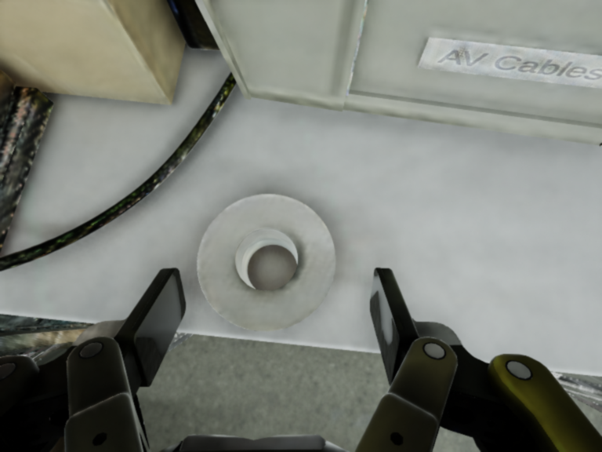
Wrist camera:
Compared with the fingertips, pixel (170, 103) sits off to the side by 5.8 centimetres to the left.
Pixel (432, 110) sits 12.6 centimetres from the camera.
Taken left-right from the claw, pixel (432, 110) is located 6.1 centimetres to the right.
